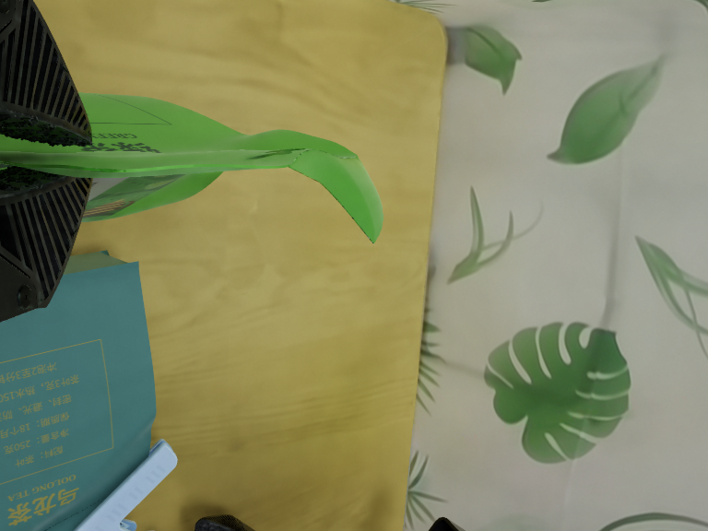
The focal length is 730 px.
the light blue bag clip located at (102,515) vs the spot at pixel (288,464) closest: The light blue bag clip located at (102,515)
the spot at pixel (216,250) observed depth: 570 millimeters
the spot at pixel (191,67) vs the spot at pixel (140,398) closest: The spot at pixel (140,398)
the spot at pixel (173,489) or the spot at pixel (119,57) nearer camera: The spot at pixel (119,57)
the spot at pixel (181,262) camera range: 550 millimeters
